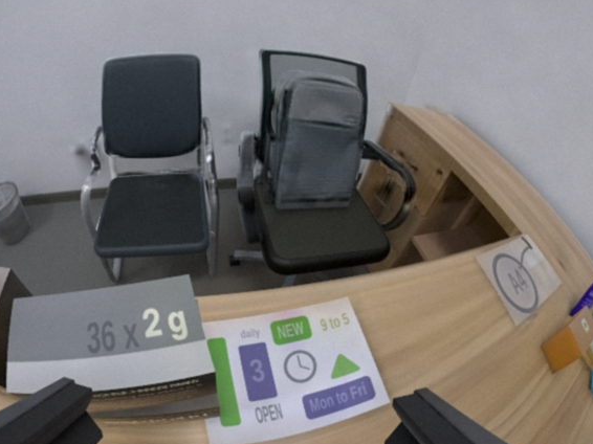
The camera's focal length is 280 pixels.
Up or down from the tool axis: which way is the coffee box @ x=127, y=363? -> Down
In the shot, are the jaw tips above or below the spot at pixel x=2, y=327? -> Below
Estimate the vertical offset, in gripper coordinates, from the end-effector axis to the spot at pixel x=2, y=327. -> Down 2.0 cm
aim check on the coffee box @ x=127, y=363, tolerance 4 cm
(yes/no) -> No
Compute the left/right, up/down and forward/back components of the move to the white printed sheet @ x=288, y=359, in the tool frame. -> Right 3.8 cm / down 8.4 cm / forward 23.4 cm
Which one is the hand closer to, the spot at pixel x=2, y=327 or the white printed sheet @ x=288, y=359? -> The spot at pixel x=2, y=327
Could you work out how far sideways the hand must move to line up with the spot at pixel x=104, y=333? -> Left 8.6 cm
